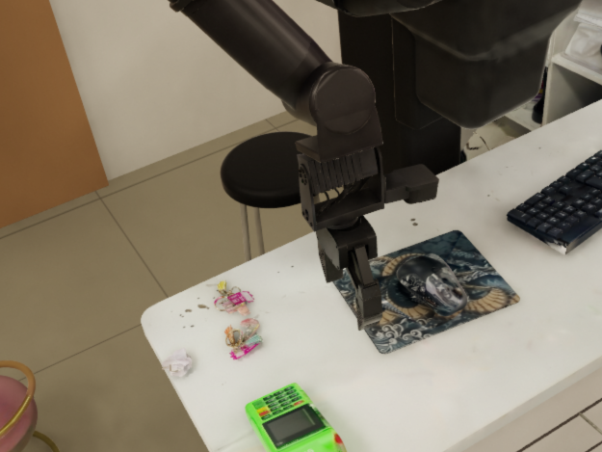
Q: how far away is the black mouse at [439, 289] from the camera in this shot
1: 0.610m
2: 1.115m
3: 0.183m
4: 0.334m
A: 2: 1.115m
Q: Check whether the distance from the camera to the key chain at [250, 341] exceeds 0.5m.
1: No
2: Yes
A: 2: Yes
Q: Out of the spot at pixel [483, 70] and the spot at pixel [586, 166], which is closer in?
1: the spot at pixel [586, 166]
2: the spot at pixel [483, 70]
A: 2: the spot at pixel [483, 70]
